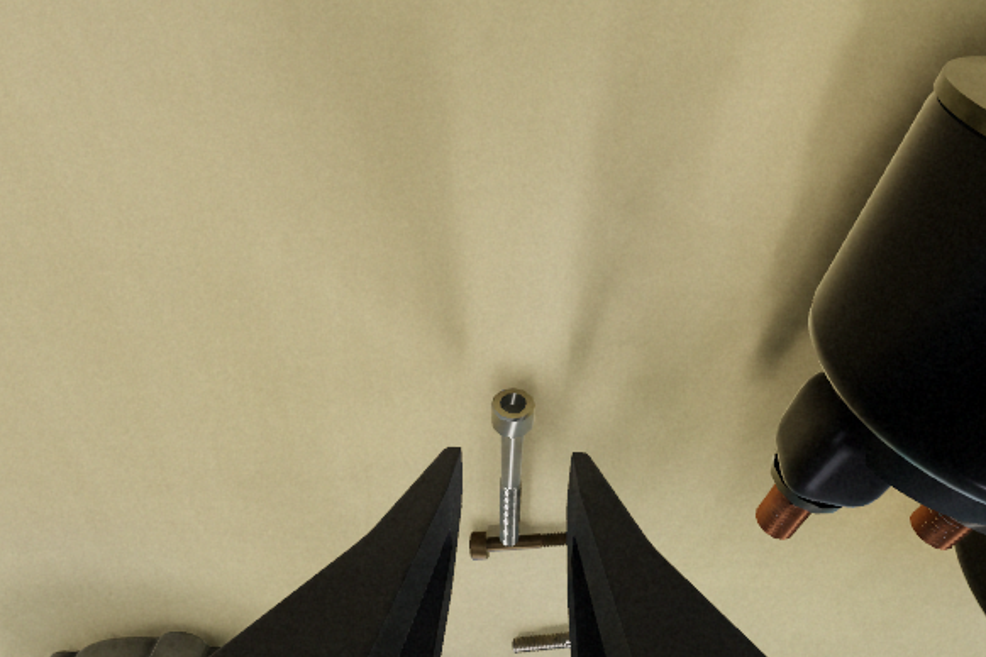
Question: What's the left/right, up/down, in/out move that gets the jaws onto the thin dark brown bolt at (536,541)? Answer in cm.
Answer: Should be 0.3 centimeters to the right, 4.6 centimeters down and 2.2 centimeters forward.

Question: What's the sideways correction so the jaws line up with the spot at pixel (527,395)? Answer in cm.
Answer: My estimate is 0.2 centimeters to the right.

Question: How far to the side of the end effector does the silver-grey bolt at (522,414) lie? Answer in cm.
Answer: 0.1 centimeters to the right to line up with the silver-grey bolt at (522,414).

Question: How big a vertical shift, in the gripper's frame, aims the gripper at the silver-grey bolt at (522,414)? Answer in cm.
Answer: 0.7 centimeters up in the tool frame.

